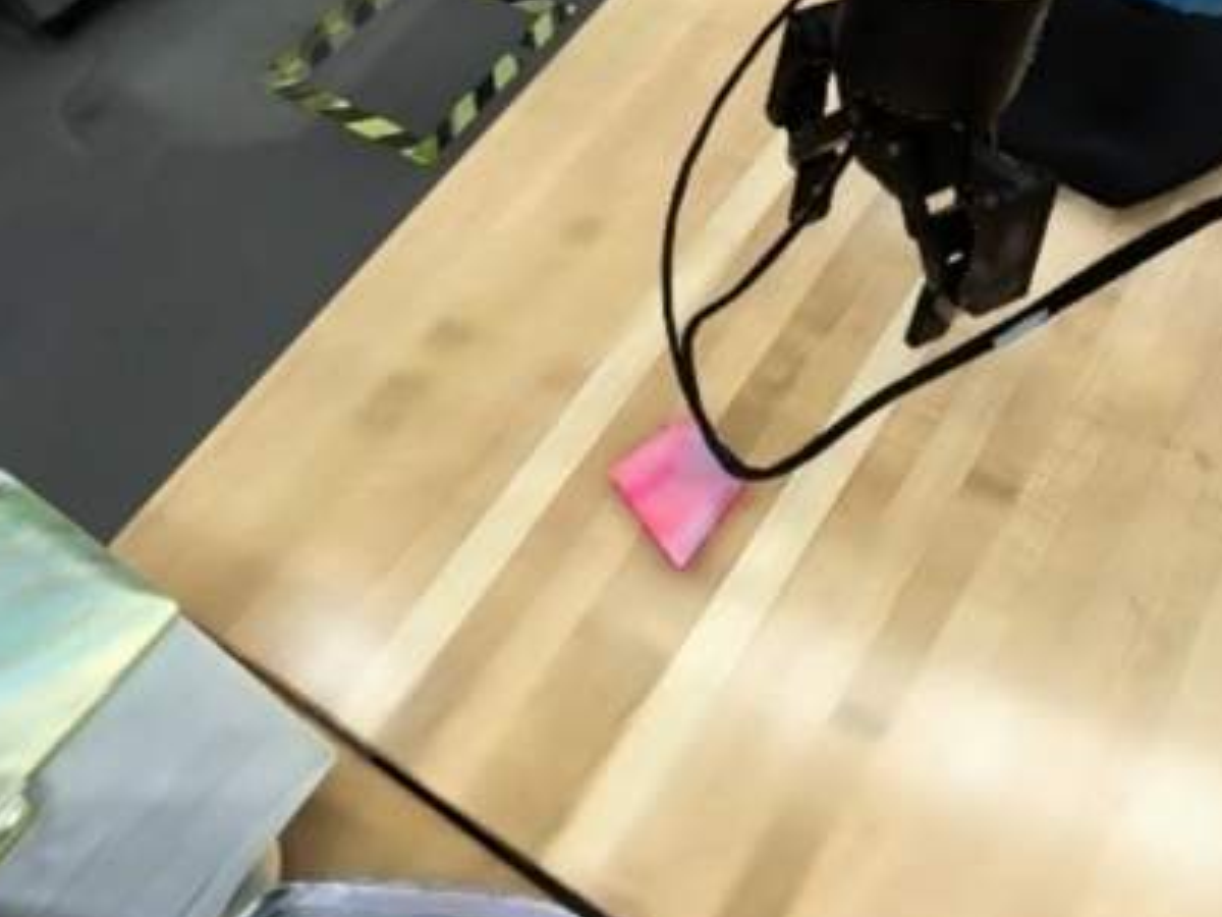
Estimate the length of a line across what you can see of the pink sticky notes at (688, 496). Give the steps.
True size ~ 6.1 cm
Endpoints: (648, 444), (714, 530)
Size in pixels = sqrt((714 - 648)**2 + (530 - 444)**2) = 108 px
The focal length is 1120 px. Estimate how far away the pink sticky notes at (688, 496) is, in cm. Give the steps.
Distance from the camera = focal length * true size / size in pixels = 1120 * 6.1 / 108 = 63.3 cm
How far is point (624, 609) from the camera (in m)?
0.572
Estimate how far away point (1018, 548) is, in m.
0.567
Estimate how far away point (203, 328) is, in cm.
200.0
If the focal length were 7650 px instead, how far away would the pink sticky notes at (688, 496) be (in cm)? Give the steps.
Distance from the camera = focal length * true size / size in pixels = 7650 * 6.1 / 108 = 432.1 cm
